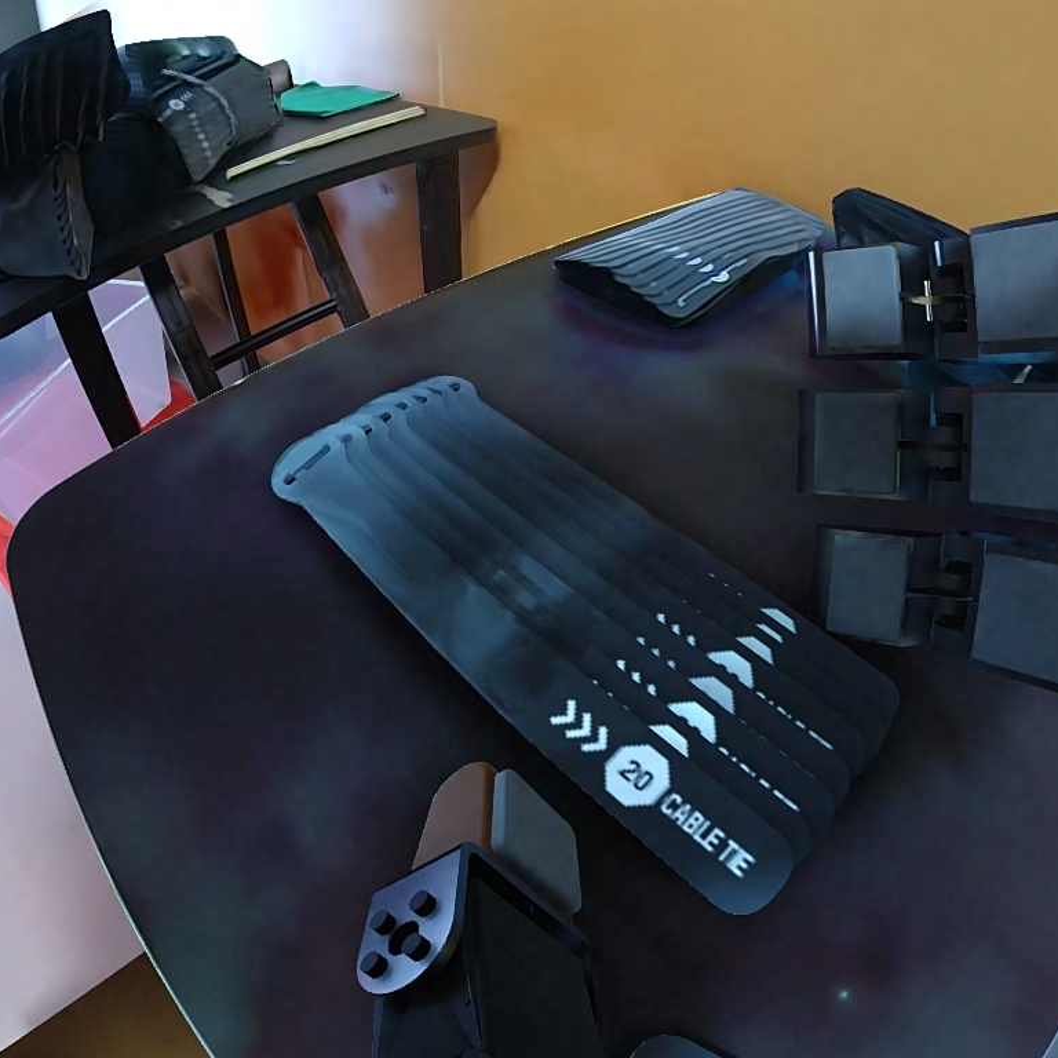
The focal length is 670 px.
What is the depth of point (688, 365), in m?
0.27
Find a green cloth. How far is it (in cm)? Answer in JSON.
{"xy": [343, 101], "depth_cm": 61.6}
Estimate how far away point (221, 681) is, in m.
0.17
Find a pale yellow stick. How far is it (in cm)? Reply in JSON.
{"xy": [270, 159], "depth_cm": 46.9}
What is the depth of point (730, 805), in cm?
13.1
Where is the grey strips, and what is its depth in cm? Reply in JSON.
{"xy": [482, 649], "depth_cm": 16.4}
